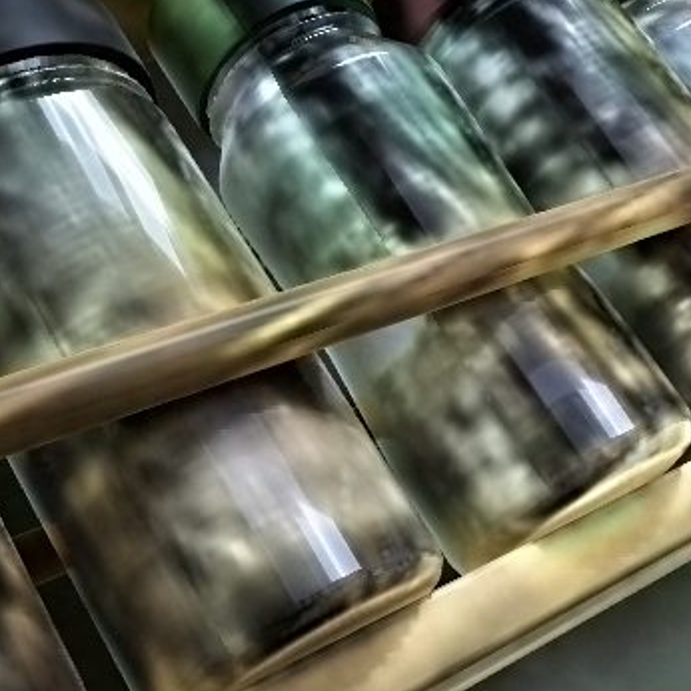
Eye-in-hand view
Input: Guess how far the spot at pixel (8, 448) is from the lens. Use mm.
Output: 142
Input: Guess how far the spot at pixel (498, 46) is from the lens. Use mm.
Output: 223
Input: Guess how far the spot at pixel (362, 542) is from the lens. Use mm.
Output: 154
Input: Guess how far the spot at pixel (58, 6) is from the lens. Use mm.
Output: 187
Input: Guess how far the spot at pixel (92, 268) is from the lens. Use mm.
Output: 166
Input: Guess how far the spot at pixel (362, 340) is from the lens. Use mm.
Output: 191
